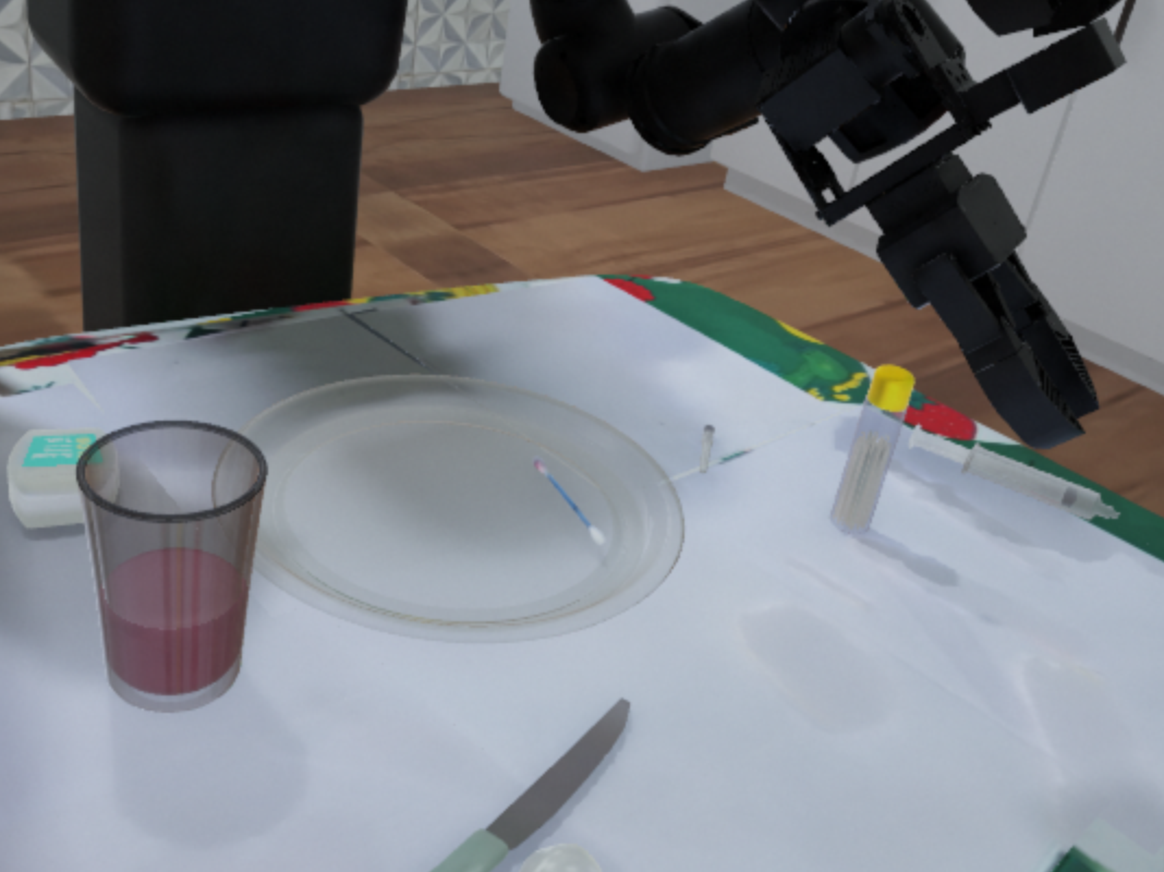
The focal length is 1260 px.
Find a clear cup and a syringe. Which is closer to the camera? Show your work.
Clear cup: at (190, 580), depth ~ 46.1 cm
Syringe: at (1012, 478), depth ~ 74.6 cm
Comparison: 46.1 < 74.6
Closer to the camera: clear cup
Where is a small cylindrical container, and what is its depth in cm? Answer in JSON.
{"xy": [873, 439], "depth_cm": 65.6}
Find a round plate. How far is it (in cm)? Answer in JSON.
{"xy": [482, 561], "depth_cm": 60.4}
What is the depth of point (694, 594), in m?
0.619
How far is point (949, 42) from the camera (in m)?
0.777
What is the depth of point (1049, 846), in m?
0.505
